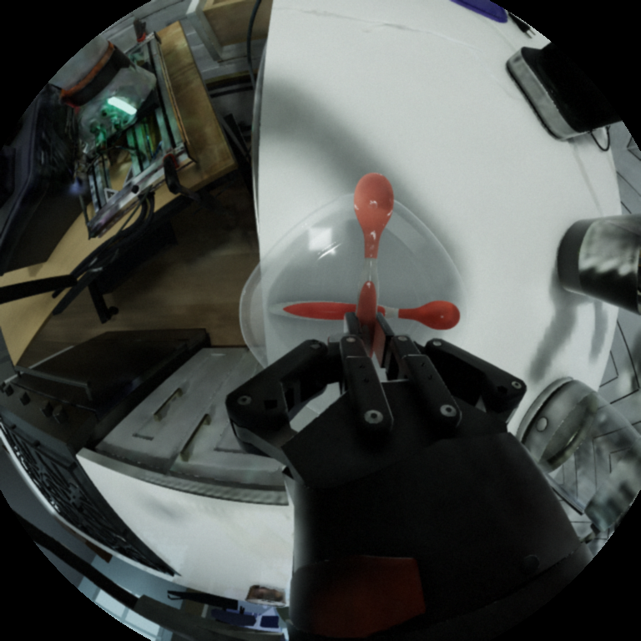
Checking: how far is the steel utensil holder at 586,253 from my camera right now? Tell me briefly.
Looks like 158 millimeters.

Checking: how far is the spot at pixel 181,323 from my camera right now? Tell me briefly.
Looks like 1175 millimeters.

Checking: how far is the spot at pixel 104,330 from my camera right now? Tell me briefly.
Looks like 1184 millimeters.

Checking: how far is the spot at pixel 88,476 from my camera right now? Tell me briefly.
Looks like 322 millimeters.

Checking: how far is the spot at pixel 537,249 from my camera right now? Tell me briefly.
Looks like 212 millimeters.

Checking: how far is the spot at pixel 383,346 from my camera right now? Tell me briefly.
Looks like 138 millimeters.

